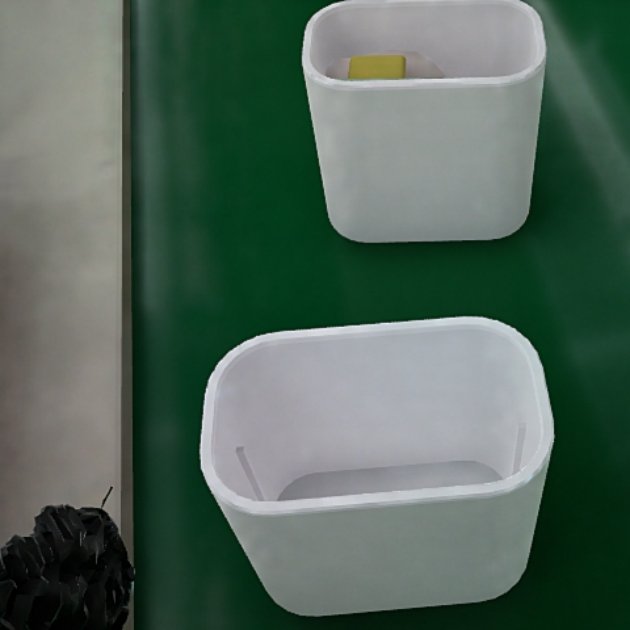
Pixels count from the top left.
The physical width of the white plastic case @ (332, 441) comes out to 42 millimetres.
